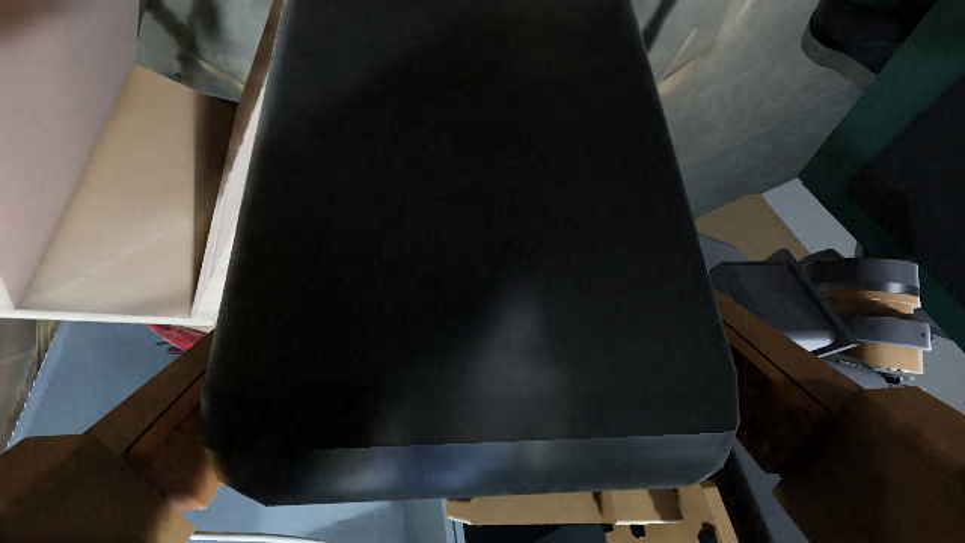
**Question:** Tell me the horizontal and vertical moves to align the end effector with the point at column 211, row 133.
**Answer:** Left: 29.5cm / up: 0.8cm.

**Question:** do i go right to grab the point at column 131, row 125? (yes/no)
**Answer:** No.

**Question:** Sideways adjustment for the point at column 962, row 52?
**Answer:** Right: 31.8cm.

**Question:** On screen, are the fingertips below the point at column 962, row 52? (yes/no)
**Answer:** Yes.

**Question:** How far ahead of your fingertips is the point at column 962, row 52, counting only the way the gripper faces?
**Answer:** 17.1cm.

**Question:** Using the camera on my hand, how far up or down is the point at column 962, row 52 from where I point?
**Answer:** Up: 6.7cm.

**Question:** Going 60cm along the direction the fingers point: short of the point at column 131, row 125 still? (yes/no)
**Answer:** No.

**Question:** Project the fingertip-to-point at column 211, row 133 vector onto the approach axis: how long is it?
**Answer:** 33.6cm.

